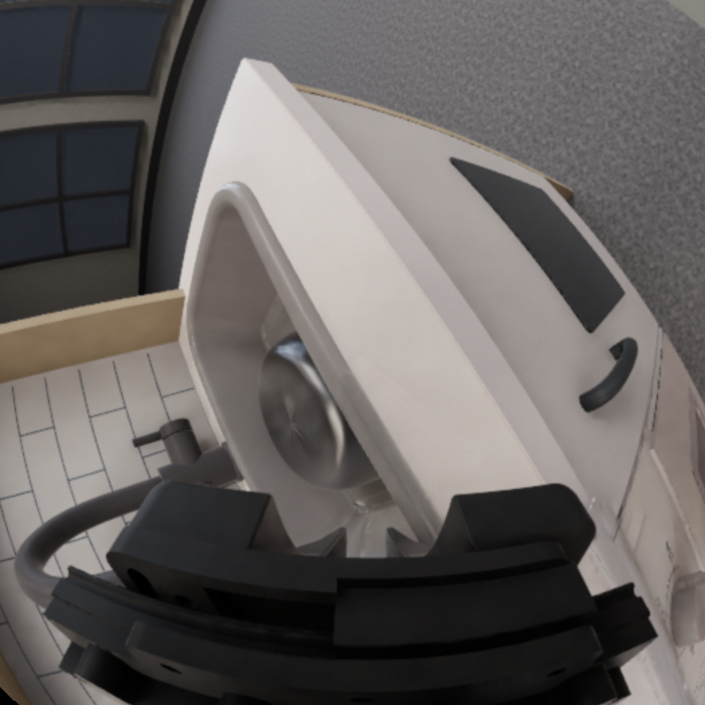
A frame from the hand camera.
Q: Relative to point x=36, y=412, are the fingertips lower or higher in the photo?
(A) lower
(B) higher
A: A
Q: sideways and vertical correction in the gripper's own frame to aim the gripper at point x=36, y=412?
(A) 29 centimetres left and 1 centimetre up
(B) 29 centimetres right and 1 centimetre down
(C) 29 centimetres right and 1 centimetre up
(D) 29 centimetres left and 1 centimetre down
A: D
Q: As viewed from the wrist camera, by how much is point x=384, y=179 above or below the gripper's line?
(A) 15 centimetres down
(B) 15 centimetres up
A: B
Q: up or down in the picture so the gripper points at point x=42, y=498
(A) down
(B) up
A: A
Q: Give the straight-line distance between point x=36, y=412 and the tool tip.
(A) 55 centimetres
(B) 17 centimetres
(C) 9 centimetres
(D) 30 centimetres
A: D
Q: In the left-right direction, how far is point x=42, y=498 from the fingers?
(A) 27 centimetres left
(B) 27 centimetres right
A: A
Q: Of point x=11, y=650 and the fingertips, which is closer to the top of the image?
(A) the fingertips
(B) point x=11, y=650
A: A
